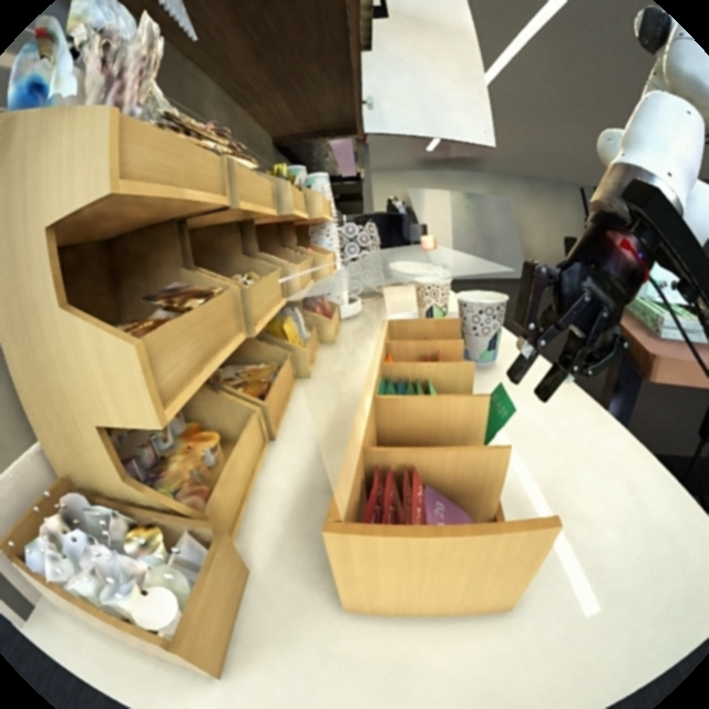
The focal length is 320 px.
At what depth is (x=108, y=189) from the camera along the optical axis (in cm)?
10.7

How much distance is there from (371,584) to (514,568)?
0.247 ft

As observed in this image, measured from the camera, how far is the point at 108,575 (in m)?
0.122

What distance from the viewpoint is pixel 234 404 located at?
0.328m

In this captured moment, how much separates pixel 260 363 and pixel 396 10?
4.867 ft

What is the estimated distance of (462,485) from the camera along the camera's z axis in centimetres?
19.4

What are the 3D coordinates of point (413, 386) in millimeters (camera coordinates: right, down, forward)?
(61, 33, 325)

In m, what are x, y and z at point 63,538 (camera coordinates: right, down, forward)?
(-0.192, 0.122, 0.122)

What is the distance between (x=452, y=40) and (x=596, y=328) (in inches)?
58.04

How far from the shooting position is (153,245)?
0.871 ft

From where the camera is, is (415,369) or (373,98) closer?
(415,369)

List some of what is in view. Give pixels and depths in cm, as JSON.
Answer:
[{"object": "wooden rack", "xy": [217, 243], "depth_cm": 42.2}, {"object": "red tea bags", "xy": [390, 507], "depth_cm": 17.0}, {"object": "white disc", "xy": [156, 606], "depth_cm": 11.1}, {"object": "tea bag box", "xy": [453, 435], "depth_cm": 26.0}]

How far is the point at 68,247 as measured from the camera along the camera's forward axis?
0.204 metres

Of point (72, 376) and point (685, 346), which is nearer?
point (72, 376)

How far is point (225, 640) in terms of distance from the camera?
131 mm

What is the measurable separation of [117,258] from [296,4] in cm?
48.0

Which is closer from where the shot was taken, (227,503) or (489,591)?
(489,591)

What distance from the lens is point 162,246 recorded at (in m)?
0.266
